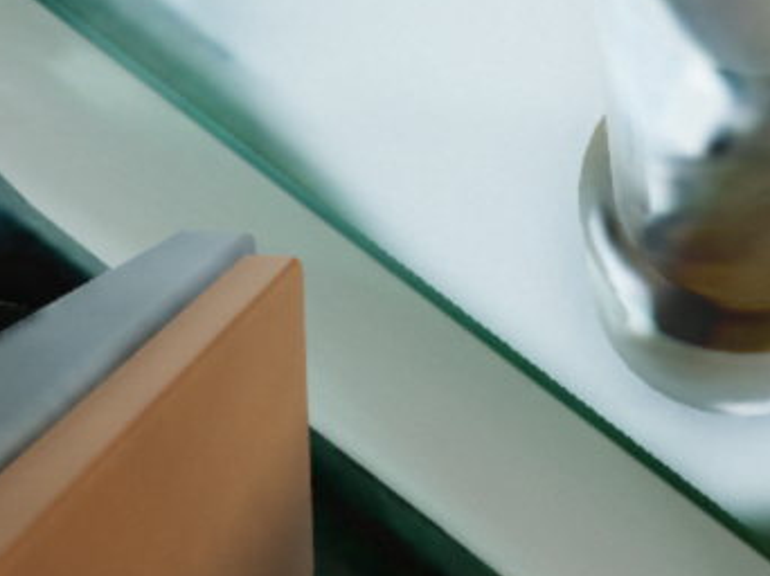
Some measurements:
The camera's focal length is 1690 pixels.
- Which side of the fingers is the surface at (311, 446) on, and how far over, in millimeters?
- It comes to 93 millimeters to the left.
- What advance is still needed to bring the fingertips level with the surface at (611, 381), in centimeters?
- Close to 5.9 centimeters.
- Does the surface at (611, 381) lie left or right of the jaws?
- Left, as far as I can tell.
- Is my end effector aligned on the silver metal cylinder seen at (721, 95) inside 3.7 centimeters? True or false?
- true
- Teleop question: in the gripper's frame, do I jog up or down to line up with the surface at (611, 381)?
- You'd move down.
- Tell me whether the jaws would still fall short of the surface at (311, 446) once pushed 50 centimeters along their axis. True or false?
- false
